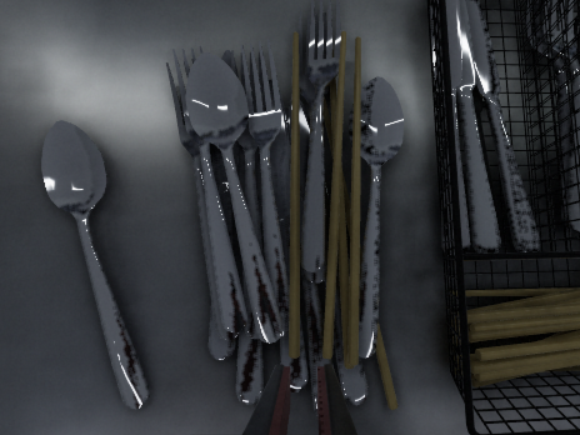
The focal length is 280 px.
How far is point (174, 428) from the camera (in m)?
0.187
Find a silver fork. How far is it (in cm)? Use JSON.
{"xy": [316, 70], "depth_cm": 20.0}
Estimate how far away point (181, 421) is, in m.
0.187
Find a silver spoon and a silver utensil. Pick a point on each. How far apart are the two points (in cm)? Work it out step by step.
Silver spoon: pixel (75, 195), depth: about 19.1 cm
Silver utensil: pixel (246, 351), depth: about 18.6 cm
Offset across the image: about 15.5 cm
Depth offset = 19.1 - 18.6 = 0.5 cm
Total distance = sqrt(offset across the image^2 + depth offset^2) = sqrt(15.5^2 + 0.5^2) = 15.5 cm
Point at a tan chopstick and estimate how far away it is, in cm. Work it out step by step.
Pixel: (294, 323)
Edges: (294, 32), (294, 358)
Size in the image = 358 - 32 = 326 px
Actual size: about 22.0 cm
Distance = focal length * actual size / size in the image = 280 * 22.0 / 326 = 18.9 cm
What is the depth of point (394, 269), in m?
0.202
